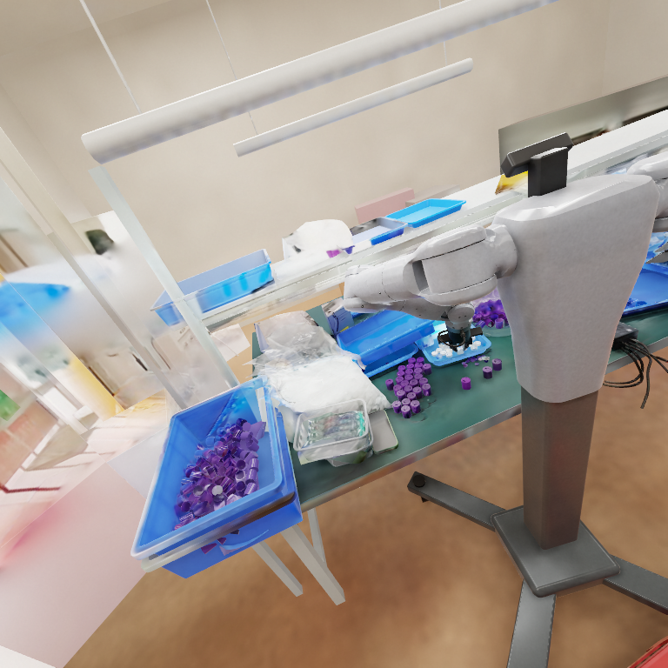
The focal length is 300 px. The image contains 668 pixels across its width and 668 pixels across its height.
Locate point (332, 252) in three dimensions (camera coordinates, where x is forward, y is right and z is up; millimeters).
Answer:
(1102, -5, 295)

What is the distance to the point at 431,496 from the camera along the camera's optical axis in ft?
4.300

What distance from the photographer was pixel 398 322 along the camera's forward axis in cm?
130.0

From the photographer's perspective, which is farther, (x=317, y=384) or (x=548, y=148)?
(x=317, y=384)

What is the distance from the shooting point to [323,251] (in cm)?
109.1

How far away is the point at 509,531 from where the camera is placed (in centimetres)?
109.6

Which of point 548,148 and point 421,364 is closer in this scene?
point 548,148

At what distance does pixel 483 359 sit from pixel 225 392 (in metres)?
0.899

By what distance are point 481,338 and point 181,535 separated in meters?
1.066

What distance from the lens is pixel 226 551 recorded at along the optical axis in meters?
0.727

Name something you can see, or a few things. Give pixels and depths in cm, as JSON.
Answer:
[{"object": "white bag", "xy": [316, 246], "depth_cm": 107.8}, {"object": "blue bin", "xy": [235, 281], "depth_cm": 96.2}]

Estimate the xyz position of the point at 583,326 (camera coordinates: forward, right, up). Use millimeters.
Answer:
(556, 456, 14)

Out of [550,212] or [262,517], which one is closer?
[550,212]

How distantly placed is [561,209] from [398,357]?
0.803 meters

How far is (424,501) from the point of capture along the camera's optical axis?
1389mm

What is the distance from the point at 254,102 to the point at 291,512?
0.888 meters

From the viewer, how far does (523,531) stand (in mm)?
1086

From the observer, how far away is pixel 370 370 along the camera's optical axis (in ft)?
3.926
